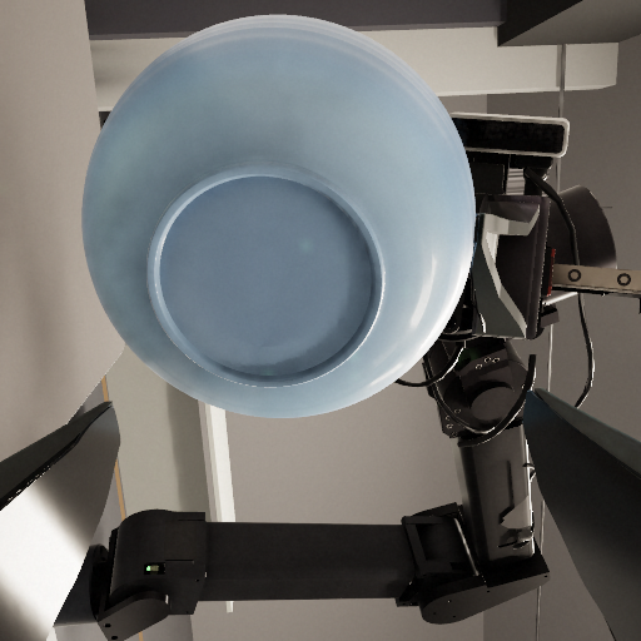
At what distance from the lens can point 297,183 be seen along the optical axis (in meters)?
0.153

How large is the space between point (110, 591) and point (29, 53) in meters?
0.537

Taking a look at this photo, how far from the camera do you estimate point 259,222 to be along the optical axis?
0.513 ft

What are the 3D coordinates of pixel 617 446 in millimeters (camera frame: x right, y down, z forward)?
(49, 21, 100)

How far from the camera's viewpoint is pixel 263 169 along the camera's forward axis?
149mm

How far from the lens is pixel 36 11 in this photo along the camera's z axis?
0.666 meters

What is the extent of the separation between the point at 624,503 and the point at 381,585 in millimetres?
487

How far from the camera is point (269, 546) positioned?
1.696ft

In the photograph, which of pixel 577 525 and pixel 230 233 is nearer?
pixel 577 525

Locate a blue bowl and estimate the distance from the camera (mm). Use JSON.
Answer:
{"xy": [342, 185], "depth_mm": 154}

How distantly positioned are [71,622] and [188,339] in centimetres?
43.6

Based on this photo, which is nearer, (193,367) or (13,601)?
(13,601)

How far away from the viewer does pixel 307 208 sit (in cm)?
15.5

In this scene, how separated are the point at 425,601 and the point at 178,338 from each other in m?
0.457

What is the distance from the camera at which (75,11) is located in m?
0.823

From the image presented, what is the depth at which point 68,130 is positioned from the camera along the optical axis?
747mm

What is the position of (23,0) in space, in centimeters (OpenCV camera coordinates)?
(-30.9, -33.2, 62.6)

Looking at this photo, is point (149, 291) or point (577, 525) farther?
point (149, 291)
